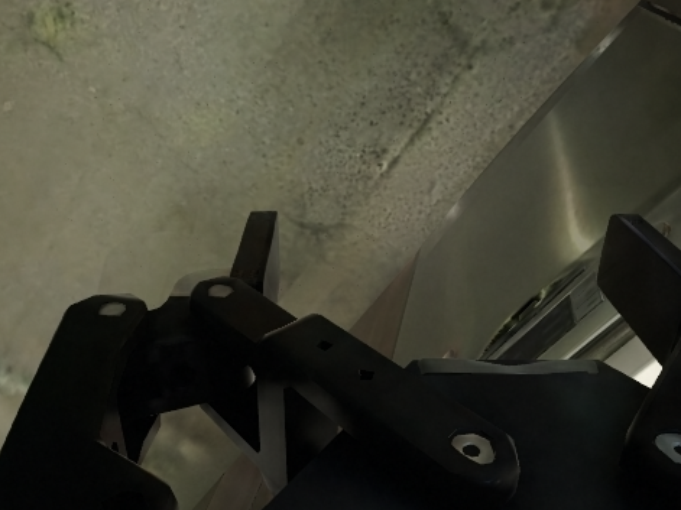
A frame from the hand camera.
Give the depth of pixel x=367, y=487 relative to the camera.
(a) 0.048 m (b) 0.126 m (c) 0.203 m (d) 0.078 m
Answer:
(d)
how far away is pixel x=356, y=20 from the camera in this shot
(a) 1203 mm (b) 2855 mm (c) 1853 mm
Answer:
(a)
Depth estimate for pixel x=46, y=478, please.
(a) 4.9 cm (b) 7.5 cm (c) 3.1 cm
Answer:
(b)
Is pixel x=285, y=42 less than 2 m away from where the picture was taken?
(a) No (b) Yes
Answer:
(b)
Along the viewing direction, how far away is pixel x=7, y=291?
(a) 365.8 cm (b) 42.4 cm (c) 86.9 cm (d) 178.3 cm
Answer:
(d)
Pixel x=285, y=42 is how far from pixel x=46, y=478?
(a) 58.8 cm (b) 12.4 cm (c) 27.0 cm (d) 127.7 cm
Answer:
(d)
